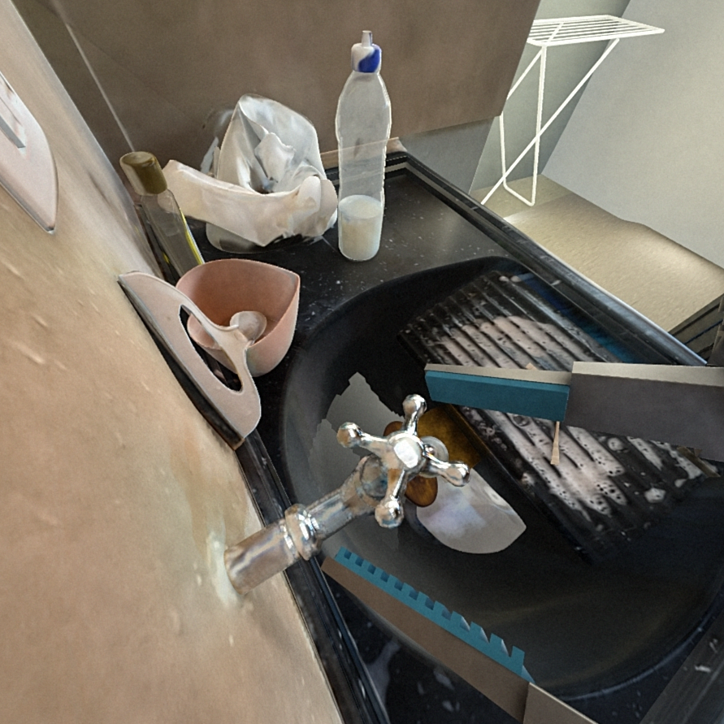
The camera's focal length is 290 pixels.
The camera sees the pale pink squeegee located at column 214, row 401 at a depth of 21.5 cm.
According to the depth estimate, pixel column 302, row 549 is 12.3 cm from the camera.
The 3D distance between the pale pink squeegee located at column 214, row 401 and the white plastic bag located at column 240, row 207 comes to 27.4 cm.
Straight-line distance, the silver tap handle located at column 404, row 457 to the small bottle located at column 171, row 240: 34.2 cm.
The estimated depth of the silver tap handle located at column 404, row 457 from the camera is 9.5 cm.
